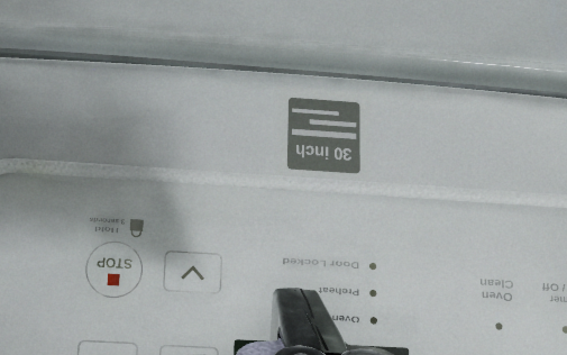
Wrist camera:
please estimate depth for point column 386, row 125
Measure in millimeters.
232 mm
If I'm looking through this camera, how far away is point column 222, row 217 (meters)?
0.214 m
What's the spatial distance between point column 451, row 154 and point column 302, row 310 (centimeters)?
10.2 cm
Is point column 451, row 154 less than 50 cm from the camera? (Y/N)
Y
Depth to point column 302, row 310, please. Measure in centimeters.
15.5 cm
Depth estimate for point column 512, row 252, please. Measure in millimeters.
232 mm
